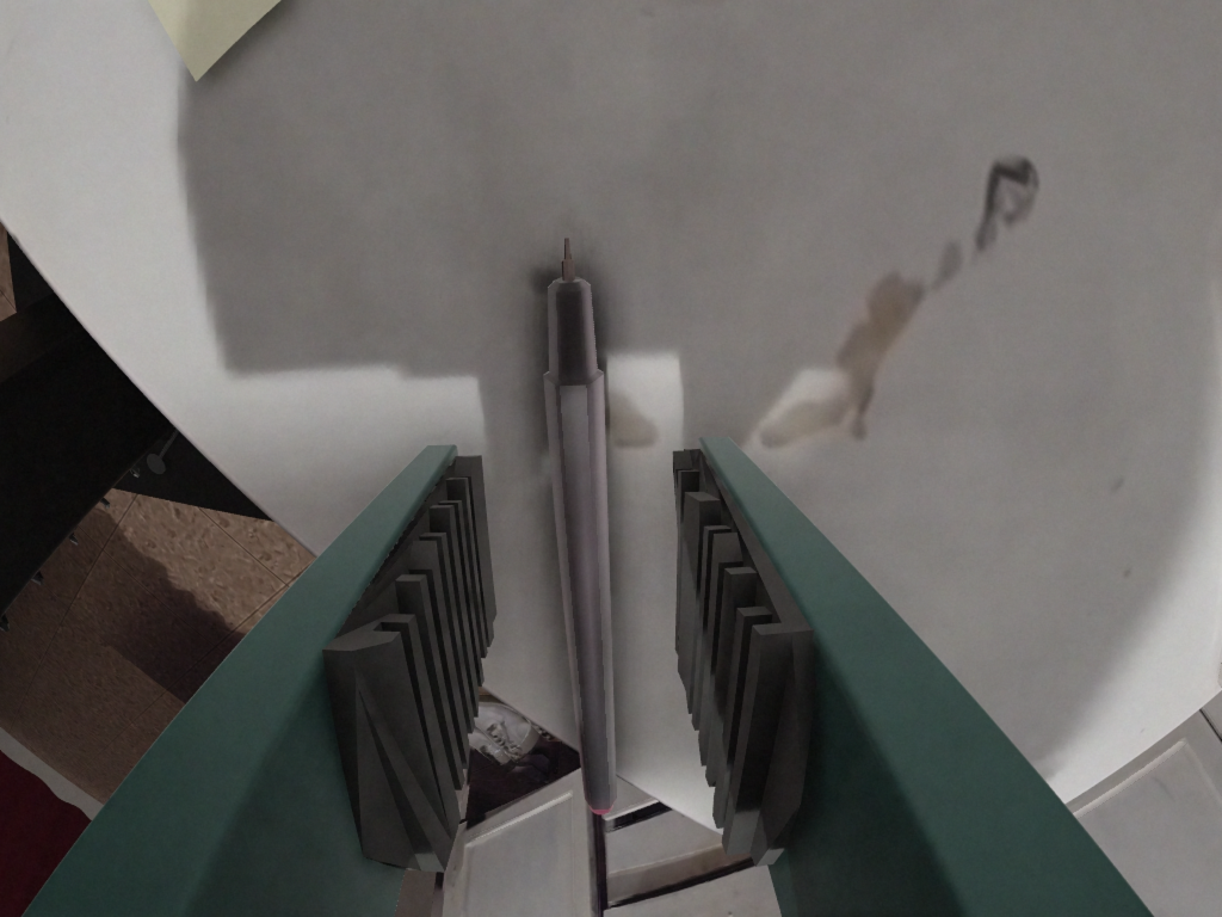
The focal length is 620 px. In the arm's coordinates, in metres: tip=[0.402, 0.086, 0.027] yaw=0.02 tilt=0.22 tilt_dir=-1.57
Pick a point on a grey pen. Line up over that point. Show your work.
Grey pen: at (576, 487)
Where the gripper would land: (581, 461)
Error right in the image ≈ 0.000 m
Error up in the image ≈ -0.004 m
Image right, in the arm's axes = (cos(yaw), sin(yaw)) = (cos(0.02), sin(0.02)) = (1.000, 0.020)
Image up, in the arm's axes = (-sin(yaw), cos(yaw)) = (-0.020, 1.000)
Move = error right × image right + error up × image up = 0.000 × (1.000, 0.020) + (-0.004) × (-0.020, 1.000) = (0.000, -0.004) m
Goal = tip + move = (0.402, 0.086) + (0.000, -0.004) = (0.402, 0.082) m
Length of the move = √(0.000² + (-0.004)²) = 0.004 m
Lined up before the move (within 0.02 m)? 0.004 < 0.02, so yes
